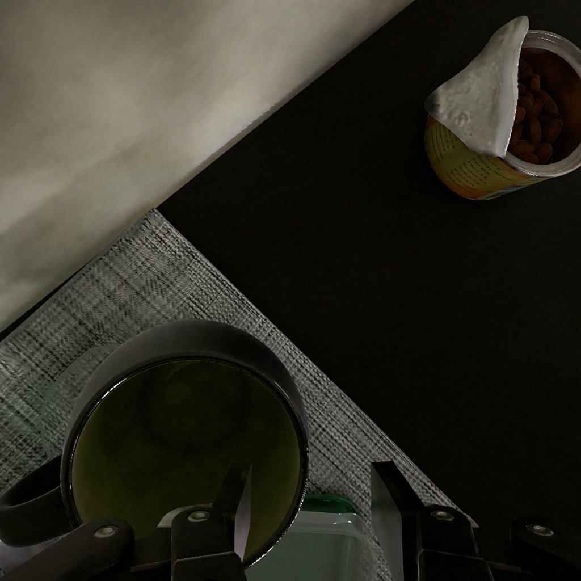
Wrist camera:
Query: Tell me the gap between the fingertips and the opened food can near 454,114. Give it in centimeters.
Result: Roughly 21.2 cm.
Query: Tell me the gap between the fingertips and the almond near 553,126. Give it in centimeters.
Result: Roughly 26.9 cm.
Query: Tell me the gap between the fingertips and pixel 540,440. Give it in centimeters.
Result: Roughly 24.6 cm.
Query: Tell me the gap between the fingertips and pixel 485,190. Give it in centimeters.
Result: Roughly 22.7 cm.
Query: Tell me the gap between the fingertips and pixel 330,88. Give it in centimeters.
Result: Roughly 24.9 cm.
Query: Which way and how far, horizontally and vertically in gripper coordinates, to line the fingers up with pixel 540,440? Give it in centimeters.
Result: 17.7 cm to the right, 3.7 cm down.
